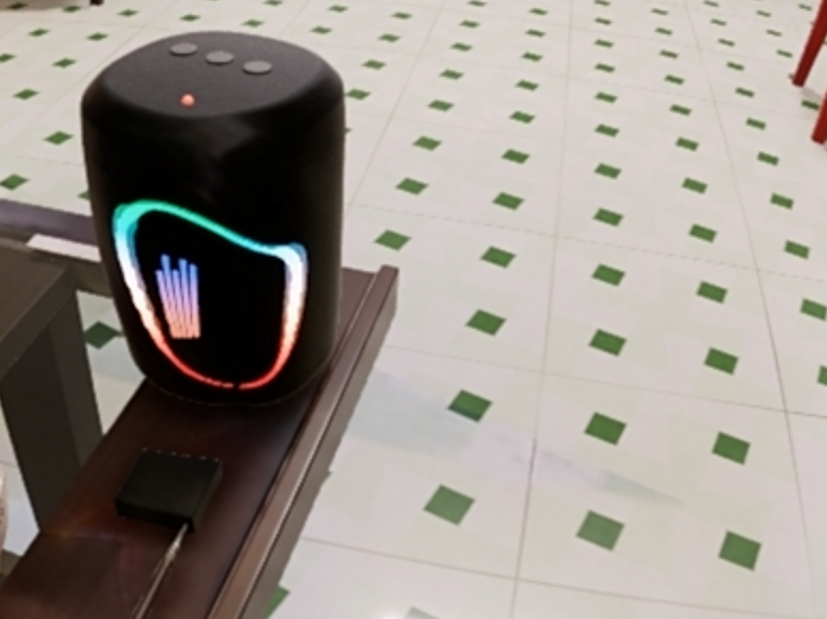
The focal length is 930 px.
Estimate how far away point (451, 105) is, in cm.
163.3
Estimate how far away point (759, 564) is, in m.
0.819
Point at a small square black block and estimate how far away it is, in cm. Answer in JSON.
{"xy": [182, 500], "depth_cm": 32.6}
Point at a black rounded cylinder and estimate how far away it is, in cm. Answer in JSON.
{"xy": [199, 274], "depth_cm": 32.3}
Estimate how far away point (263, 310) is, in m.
0.337
